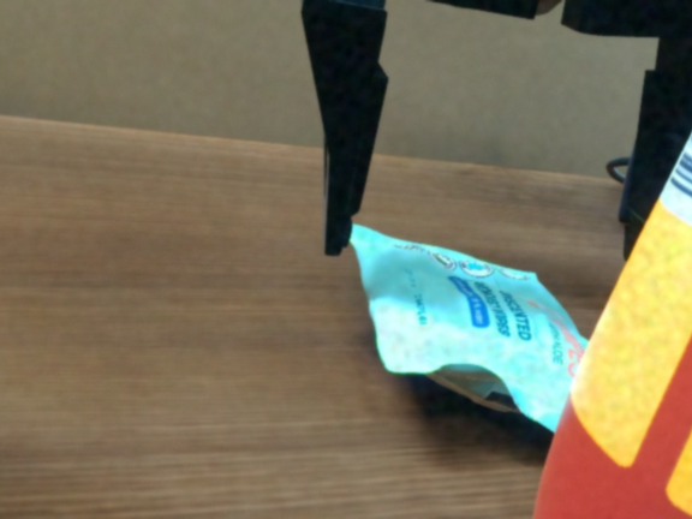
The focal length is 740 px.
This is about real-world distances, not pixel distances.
Pixel (380, 172) and pixel (589, 507) are 36.8cm apart.
Pixel (3, 347) sits 20.3cm from the camera.
The estimated depth of pixel (103, 303) from the camera is 23.9cm.
distance from pixel (3, 347) to pixel (91, 487) is roughly 6.5cm
Between pixel (380, 172) and pixel (589, 507), the more distant from the lens is pixel (380, 172).
Pixel (103, 303) and pixel (329, 320) are 7.7cm apart.
Seen from the camera, of pixel (91, 487) and pixel (329, 320) the further one is pixel (329, 320).
From where the picture was taken, pixel (612, 310) is about 12.7cm away.
